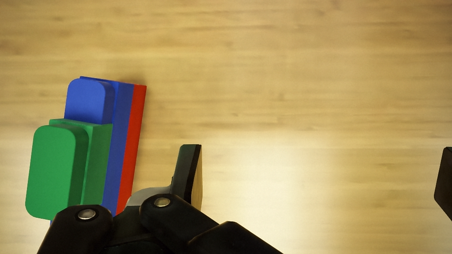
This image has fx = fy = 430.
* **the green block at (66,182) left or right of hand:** left
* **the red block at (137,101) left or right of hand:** left
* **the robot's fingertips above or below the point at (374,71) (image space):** below
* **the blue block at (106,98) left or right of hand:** left
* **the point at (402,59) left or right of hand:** right
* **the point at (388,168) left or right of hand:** right
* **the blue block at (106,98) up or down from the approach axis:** down
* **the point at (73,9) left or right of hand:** left
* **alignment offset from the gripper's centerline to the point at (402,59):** 0.114 m to the right, then 0.012 m down
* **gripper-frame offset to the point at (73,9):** 0.184 m to the left, then 0.025 m up, then 0.256 m forward
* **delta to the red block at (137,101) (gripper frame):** 0.118 m to the left, then 0.046 m down, then 0.203 m forward
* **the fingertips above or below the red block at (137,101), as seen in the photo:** below
